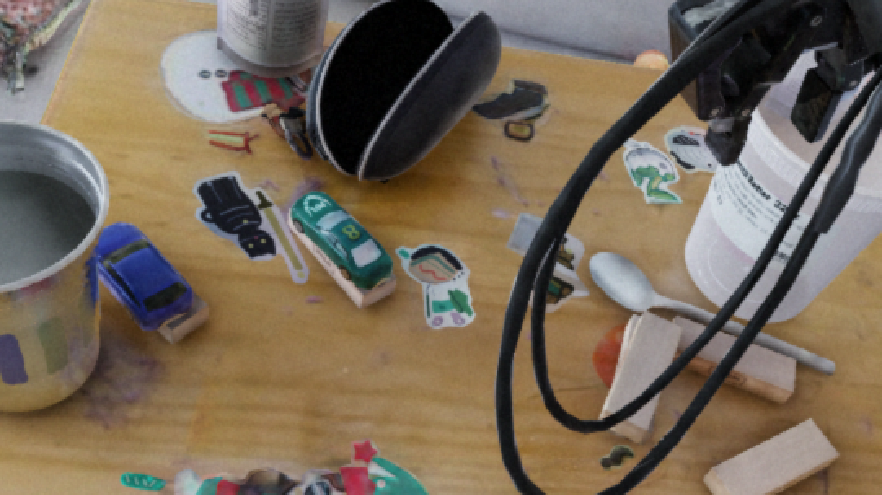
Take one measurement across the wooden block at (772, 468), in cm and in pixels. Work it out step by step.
Actual size ~ 2.6 cm
Opposite edges: (759, 444), (783, 489)
Size in pixels = sqrt((783 - 759)**2 + (489 - 444)**2) = 51 px
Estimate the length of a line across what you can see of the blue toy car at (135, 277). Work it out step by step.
Actual size ~ 3.3 cm
Opposite edges: (114, 297), (162, 254)
Size in pixels = sqrt((162 - 114)**2 + (297 - 254)**2) = 64 px
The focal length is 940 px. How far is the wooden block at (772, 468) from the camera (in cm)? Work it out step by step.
Depth = focal length * actual size / size in pixels = 940 * 2.6 / 51 = 47.9 cm
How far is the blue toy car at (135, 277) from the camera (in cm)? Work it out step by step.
Depth = focal length * actual size / size in pixels = 940 * 3.3 / 64 = 48.5 cm
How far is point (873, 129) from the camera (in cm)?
29.6
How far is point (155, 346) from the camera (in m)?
0.500
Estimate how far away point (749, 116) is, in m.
0.461
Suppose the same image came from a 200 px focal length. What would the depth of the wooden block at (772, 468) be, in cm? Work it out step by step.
Depth = focal length * actual size / size in pixels = 200 * 2.6 / 51 = 10.2 cm
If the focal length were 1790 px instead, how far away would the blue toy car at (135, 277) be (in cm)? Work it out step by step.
Depth = focal length * actual size / size in pixels = 1790 * 3.3 / 64 = 92.3 cm
